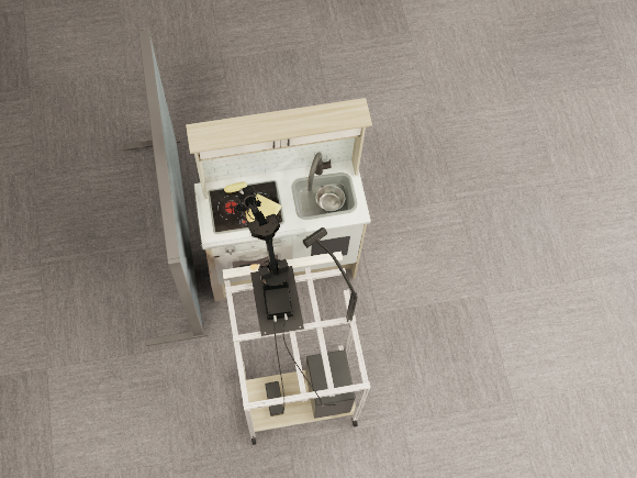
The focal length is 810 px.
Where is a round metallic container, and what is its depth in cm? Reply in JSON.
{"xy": [332, 202], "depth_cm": 326.9}
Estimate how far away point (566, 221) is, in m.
3.871
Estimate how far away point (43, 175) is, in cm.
397.4
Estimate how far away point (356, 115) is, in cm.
284.6
